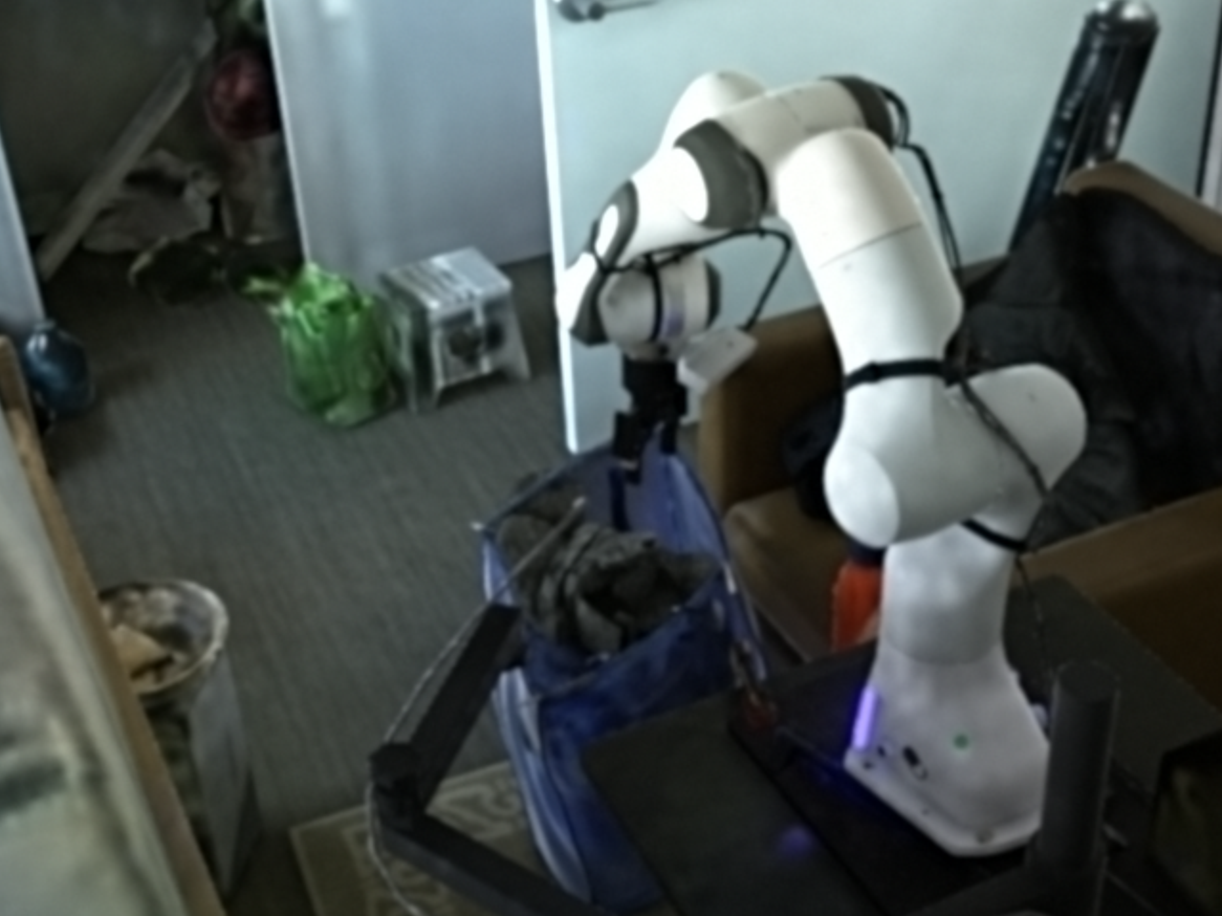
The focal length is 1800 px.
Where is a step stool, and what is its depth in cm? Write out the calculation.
Location: (421, 314)
Opposite edges: (430, 260), (463, 378)
Apparent span = √((463 - 430)² + (378 - 260)²) = 123 px
True span ≈ 26.3 cm
Distance from the camera = focal length × true span / apparent span = 1800 × 26.3 / 123 = 384.9 cm
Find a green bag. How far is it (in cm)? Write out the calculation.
Location: (327, 368)
Opposite edges: (303, 265), (355, 422)
Apparent span = √((355 - 303)² + (422 - 265)²) = 165 px
True span ≈ 35.3 cm
Distance from the camera = focal length × true span / apparent span = 1800 × 35.3 / 165 = 385.1 cm
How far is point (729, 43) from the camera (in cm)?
320.9
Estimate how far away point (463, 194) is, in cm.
407.0
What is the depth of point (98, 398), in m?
3.797
